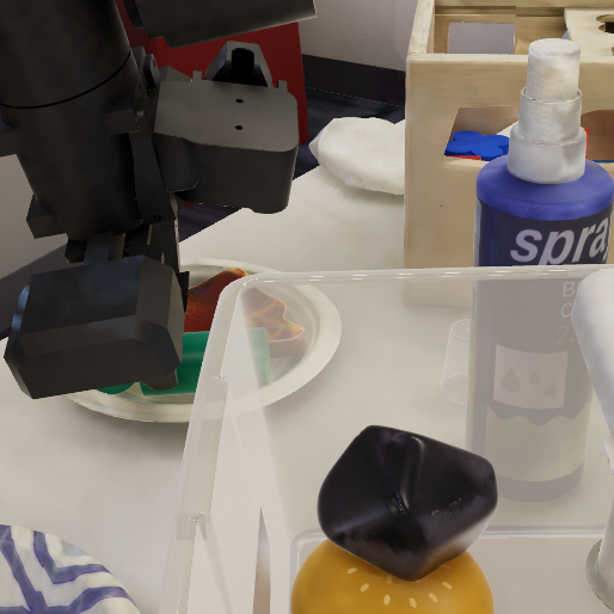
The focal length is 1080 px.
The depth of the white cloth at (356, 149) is 74.0 centimetres.
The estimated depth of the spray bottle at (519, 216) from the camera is 38.7 centimetres.
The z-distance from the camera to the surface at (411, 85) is 52.6 centimetres.
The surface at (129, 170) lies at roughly 41.8 centimetres from the camera.
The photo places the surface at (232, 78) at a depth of 45.9 centimetres.
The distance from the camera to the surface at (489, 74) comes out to 51.8 centimetres.
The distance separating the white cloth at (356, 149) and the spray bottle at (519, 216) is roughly 36.4 centimetres.
